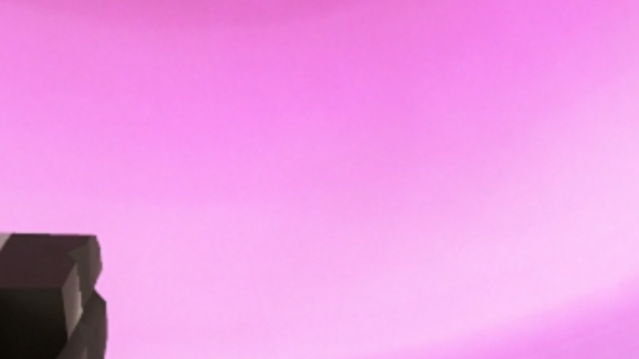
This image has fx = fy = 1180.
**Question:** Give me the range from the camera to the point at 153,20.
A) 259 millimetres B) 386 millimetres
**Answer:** A)

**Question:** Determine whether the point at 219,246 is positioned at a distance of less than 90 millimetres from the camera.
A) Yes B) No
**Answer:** B)

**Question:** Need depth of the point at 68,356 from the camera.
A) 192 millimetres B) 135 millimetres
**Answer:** B)

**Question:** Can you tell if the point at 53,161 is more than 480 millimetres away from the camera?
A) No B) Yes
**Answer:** A)

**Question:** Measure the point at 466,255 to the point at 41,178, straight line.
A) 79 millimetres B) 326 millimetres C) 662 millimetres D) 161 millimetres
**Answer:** A)

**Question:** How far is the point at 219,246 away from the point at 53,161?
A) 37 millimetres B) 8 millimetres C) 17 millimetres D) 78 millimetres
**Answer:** A)

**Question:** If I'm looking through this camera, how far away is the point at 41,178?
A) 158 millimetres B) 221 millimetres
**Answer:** B)

